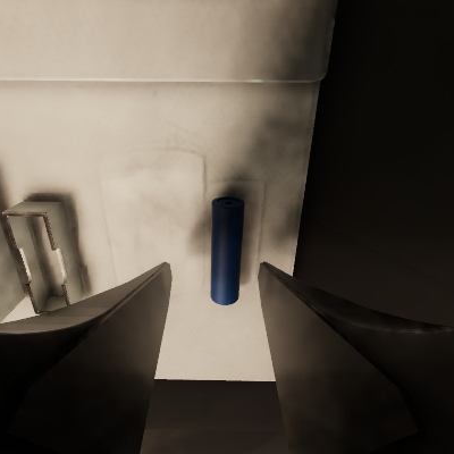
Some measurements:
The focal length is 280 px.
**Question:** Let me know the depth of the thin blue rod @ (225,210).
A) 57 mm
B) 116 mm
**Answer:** B)

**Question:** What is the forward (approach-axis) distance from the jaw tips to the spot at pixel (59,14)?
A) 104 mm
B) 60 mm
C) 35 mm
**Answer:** C)

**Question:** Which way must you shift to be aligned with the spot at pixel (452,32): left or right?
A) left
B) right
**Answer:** B)

